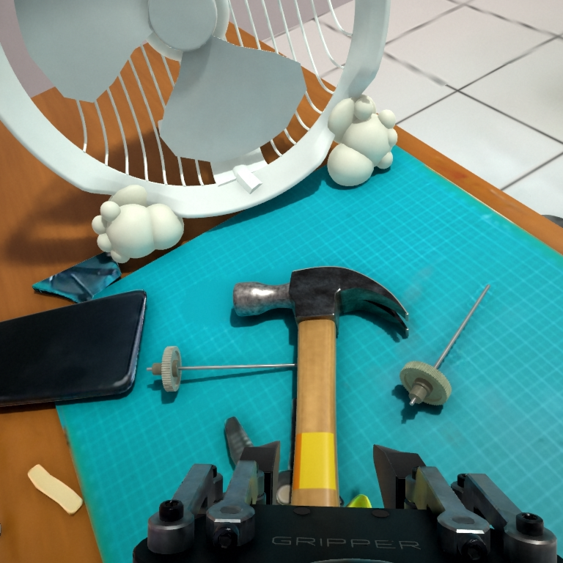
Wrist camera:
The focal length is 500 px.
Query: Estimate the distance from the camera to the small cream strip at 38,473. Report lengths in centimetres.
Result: Around 28.5 cm.
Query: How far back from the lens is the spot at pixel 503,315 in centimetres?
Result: Maybe 28.6 cm.
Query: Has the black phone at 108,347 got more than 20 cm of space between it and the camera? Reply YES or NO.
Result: YES.
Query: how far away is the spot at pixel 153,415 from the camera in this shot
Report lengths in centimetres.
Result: Maybe 29.3 cm.
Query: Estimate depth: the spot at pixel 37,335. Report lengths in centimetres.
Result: Around 34.0 cm.
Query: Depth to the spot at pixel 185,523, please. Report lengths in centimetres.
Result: Looks like 10.8 cm.
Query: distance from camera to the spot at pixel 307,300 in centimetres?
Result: That's 29.3 cm.
